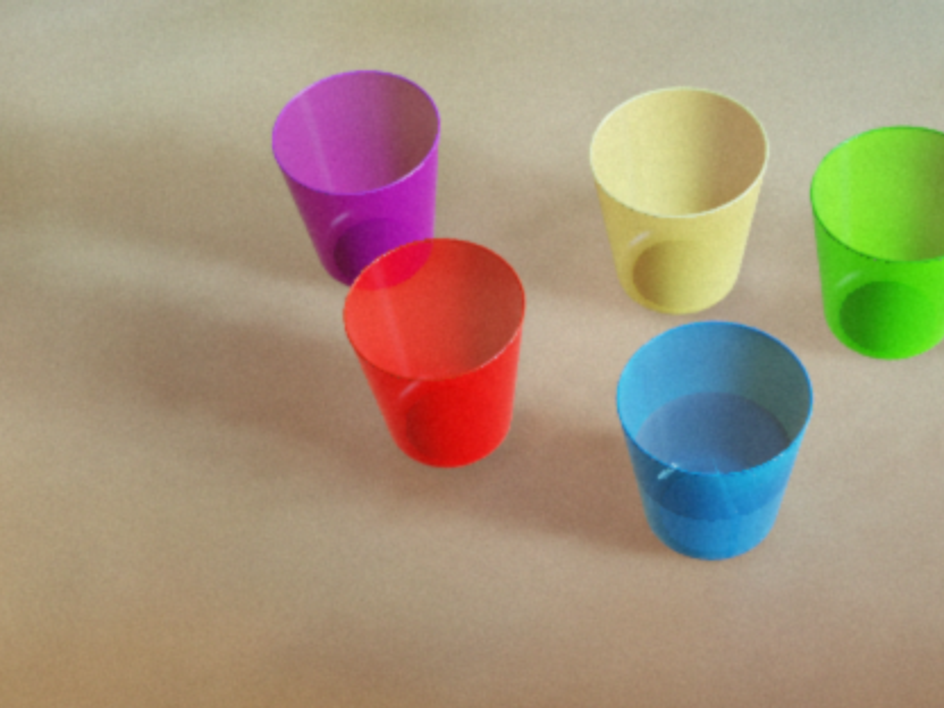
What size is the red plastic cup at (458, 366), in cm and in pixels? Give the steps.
Real size ≈ 9.9 cm
Opposite edges: (406, 245), (494, 449)
Size in pixels = sqrt((494 - 406)^2 + (449 - 245)^2) = 222 px
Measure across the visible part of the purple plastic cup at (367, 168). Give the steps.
Real size ≈ 7.1 cm
Opposite edges: (295, 199), (440, 137)
Size in pixels = sqrt((440 - 295)^2 + (199 - 137)^2) = 158 px
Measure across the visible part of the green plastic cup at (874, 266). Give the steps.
Real size ≈ 10.0 cm
Opposite edges: (842, 344), (933, 129)
Size in pixels = sqrt((933 - 842)^2 + (344 - 129)^2) = 233 px
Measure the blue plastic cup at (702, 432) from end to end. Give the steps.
Real size ≈ 9.7 cm
Opposite edges: (665, 544), (739, 324)
Size in pixels = sqrt((739 - 665)^2 + (544 - 324)^2) = 232 px
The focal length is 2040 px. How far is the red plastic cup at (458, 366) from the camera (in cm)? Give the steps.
Depth = focal length * real size / size in pixels = 2040 * 9.9 / 222 = 91.0 cm
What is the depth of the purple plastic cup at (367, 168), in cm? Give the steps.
Depth = focal length * real size / size in pixels = 2040 * 7.1 / 158 = 91.7 cm
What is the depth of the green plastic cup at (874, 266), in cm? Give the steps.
Depth = focal length * real size / size in pixels = 2040 * 10.0 / 233 = 87.6 cm
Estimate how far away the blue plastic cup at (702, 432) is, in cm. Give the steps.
Depth = focal length * real size / size in pixels = 2040 * 9.7 / 232 = 85.3 cm
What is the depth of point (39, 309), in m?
1.009
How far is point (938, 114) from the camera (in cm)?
99.4
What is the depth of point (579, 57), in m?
1.051
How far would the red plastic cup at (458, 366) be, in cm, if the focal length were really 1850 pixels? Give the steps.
Depth = focal length * real size / size in pixels = 1850 * 9.9 / 222 = 82.5 cm
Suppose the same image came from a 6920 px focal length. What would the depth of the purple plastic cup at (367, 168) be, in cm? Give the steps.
Depth = focal length * real size / size in pixels = 6920 * 7.1 / 158 = 311.0 cm
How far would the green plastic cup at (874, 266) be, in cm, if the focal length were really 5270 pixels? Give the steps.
Depth = focal length * real size / size in pixels = 5270 * 10.0 / 233 = 226.2 cm
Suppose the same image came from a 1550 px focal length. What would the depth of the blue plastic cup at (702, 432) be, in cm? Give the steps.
Depth = focal length * real size / size in pixels = 1550 * 9.7 / 232 = 64.8 cm
